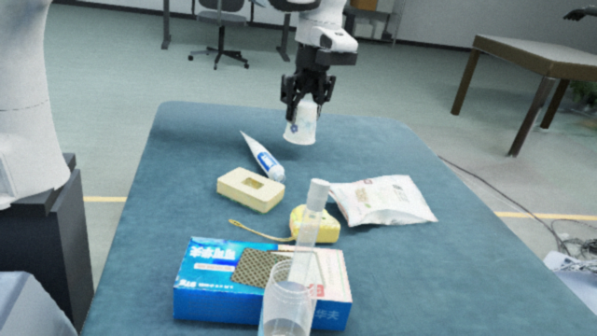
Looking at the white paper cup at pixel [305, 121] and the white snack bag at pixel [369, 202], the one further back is the white paper cup.
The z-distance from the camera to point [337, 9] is 78.0 centimetres.
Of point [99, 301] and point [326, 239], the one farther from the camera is point [326, 239].
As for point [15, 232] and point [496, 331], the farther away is point [15, 232].
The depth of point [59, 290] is 71.9 centimetres.
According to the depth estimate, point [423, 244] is 71.0 centimetres from the camera.
